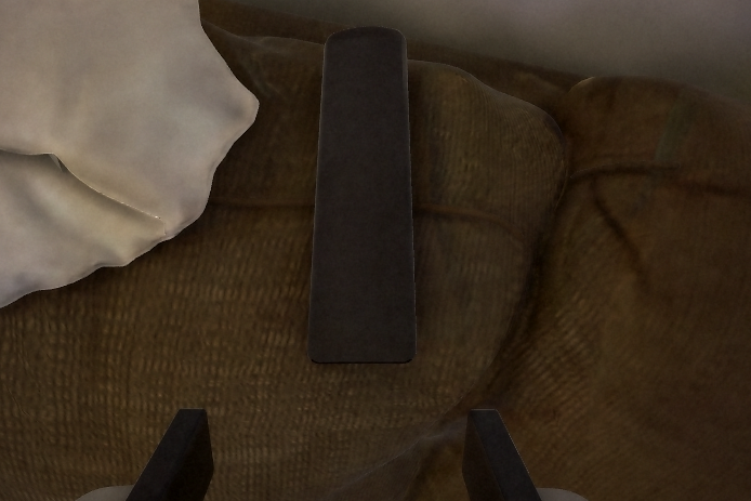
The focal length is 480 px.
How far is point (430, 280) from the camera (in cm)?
23.3
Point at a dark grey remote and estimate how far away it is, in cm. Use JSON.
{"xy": [347, 273], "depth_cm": 20.3}
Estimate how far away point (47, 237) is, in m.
0.20
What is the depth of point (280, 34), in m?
0.32
